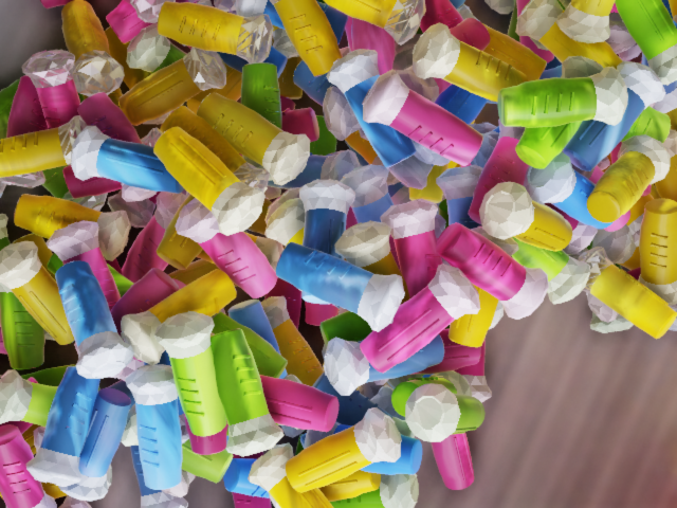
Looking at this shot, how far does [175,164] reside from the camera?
0.49 meters

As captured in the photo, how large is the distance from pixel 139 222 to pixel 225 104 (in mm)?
94

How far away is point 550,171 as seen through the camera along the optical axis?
49.8cm

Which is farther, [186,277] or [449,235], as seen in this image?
[186,277]

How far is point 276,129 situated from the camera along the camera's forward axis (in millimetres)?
503

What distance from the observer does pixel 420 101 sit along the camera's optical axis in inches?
19.12

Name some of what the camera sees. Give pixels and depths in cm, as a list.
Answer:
- green capped tube [240, 367]: 48.1 cm
- pink capped tube [522, 280]: 49.0 cm
- yellow capped tube [624, 300]: 54.1 cm
- blue tapered cylinder [302, 267]: 46.9 cm

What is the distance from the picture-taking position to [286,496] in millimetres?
516

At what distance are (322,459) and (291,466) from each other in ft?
0.06

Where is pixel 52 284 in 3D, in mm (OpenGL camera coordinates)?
(-139, -15, -530)

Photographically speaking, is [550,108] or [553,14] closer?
[550,108]

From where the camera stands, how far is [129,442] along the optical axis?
1.756ft

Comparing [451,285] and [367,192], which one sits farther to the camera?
[367,192]

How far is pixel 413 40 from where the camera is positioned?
0.54 meters

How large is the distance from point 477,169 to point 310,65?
3.78 inches

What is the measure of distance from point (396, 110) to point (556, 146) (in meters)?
0.08

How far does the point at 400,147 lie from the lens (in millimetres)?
504

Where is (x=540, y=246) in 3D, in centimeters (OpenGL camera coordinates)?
(9.5, 0.4, -51.5)
